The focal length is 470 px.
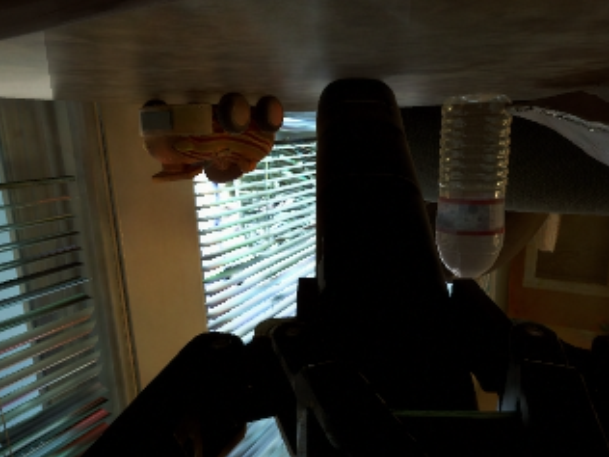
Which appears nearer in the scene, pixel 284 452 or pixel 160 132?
pixel 160 132

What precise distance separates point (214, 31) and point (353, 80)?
0.14 m

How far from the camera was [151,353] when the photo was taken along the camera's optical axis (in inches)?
23.05

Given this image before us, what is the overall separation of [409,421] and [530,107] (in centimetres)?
29.9

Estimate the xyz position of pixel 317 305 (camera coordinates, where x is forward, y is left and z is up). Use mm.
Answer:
(140, -4, -23)

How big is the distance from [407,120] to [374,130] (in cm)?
43.2

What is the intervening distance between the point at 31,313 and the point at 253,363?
45.8 centimetres

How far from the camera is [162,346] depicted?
0.60 metres

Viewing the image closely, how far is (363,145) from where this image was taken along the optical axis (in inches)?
8.78

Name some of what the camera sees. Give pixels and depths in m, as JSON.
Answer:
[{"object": "clear water bottle", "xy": [484, 118], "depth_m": 0.419}, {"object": "orange toy car", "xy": [214, 137], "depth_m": 0.350}]

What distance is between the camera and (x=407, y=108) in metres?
0.65

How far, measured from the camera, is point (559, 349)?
0.366 feet

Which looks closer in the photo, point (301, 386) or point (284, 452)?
point (301, 386)

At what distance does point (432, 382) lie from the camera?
0.13m

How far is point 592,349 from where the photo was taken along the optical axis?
11.6cm

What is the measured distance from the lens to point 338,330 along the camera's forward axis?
0.15m

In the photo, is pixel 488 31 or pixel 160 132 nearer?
pixel 488 31

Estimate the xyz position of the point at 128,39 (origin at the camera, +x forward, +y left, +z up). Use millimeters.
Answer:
(157, 59, 63)
